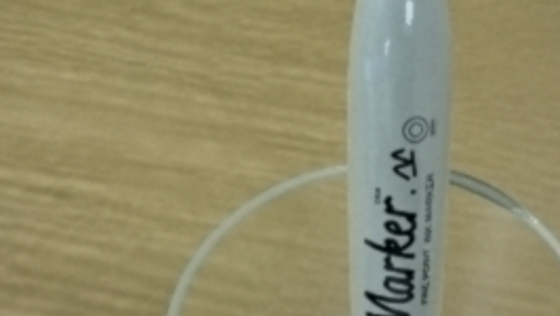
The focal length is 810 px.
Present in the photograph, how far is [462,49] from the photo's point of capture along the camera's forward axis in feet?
1.061

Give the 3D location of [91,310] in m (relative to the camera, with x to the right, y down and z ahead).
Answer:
(-0.059, 0.049, 0.261)

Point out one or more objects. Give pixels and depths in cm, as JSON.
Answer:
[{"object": "marker", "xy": [384, 167], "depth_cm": 15.0}]

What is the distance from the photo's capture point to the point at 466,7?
13.38 inches

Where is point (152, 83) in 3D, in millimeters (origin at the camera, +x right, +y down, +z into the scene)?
(-48, -28, 326)

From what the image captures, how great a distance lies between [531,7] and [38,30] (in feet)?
0.668

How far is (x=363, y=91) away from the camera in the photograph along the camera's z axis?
148 millimetres

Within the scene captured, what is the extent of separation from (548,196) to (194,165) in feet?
0.412

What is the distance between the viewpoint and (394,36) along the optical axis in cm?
14.2

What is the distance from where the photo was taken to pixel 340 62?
12.79 inches

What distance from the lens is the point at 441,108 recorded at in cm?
14.8

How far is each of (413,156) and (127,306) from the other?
0.141m

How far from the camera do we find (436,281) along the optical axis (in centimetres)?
16.2

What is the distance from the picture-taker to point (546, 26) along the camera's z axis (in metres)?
0.328
